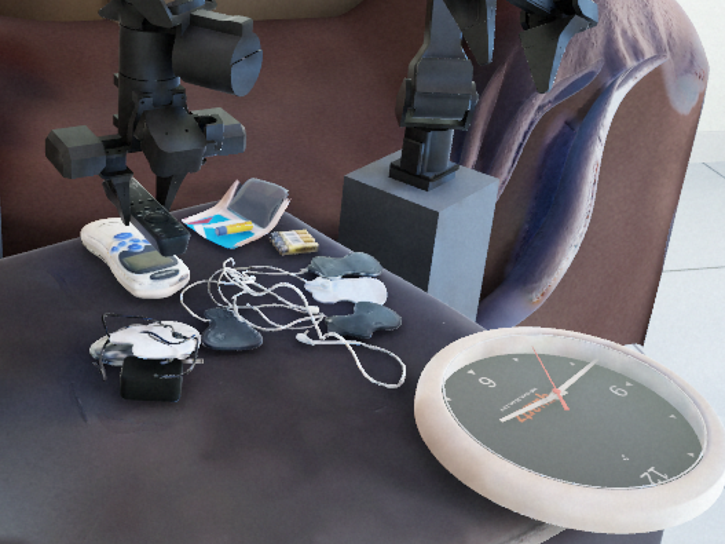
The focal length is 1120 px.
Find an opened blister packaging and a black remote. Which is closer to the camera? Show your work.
Opened blister packaging: pixel (268, 199), depth ≈ 124.6 cm
Black remote: pixel (146, 204), depth ≈ 109.6 cm
Depths: 109.6 < 124.6
Closer to the camera: black remote
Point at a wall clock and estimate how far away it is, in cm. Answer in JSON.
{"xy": [581, 413], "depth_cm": 89.3}
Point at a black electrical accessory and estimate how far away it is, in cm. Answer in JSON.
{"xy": [145, 379], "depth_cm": 94.0}
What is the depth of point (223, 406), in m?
0.95
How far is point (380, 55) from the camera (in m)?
1.83
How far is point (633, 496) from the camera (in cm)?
80.6
